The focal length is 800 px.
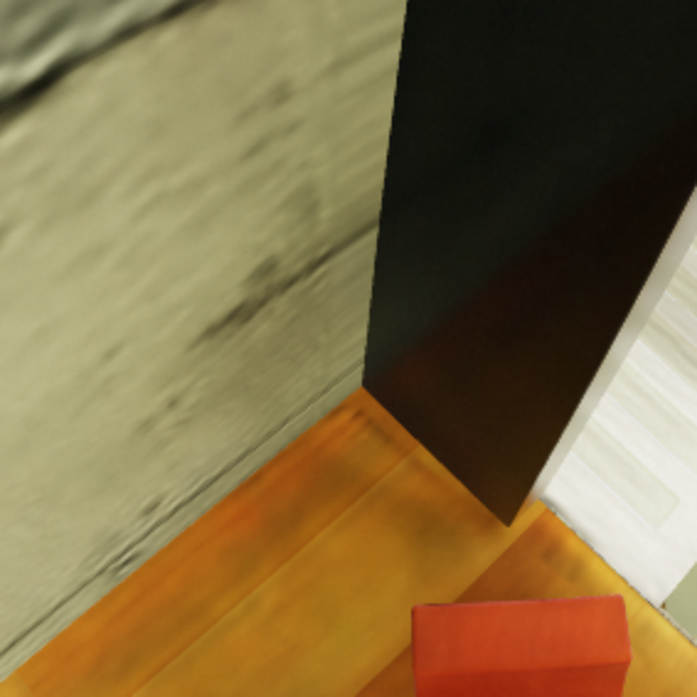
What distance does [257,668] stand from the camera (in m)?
0.151

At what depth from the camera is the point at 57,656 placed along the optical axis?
5.91 inches

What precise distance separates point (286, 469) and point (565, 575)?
6.4 centimetres

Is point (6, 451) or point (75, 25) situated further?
point (6, 451)

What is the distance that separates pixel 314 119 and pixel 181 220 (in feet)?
0.065

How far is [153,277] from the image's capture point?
0.093 m

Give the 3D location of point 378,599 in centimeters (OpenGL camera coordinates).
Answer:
(0.5, -5.2, -15.8)

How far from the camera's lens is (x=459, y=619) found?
10.3 cm

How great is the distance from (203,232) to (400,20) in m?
0.034

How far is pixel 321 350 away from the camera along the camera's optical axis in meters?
0.148

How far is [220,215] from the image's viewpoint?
94mm

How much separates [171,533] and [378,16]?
0.113 metres

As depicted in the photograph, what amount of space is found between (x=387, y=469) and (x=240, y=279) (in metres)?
0.077

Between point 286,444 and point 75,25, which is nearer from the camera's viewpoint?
point 75,25

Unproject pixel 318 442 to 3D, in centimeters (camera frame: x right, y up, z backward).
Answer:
(-0.7, -2.0, -17.4)

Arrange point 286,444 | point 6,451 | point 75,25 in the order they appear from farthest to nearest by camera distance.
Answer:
point 286,444, point 6,451, point 75,25

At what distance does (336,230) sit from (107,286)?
41 mm

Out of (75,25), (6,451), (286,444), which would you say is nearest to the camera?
(75,25)

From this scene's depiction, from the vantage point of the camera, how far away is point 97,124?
6.9 centimetres

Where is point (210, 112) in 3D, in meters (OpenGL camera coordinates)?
(-0.014, 0.024, -0.079)

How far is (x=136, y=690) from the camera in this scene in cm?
14.8

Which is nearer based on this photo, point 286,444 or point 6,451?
point 6,451

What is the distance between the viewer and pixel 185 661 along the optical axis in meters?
0.151
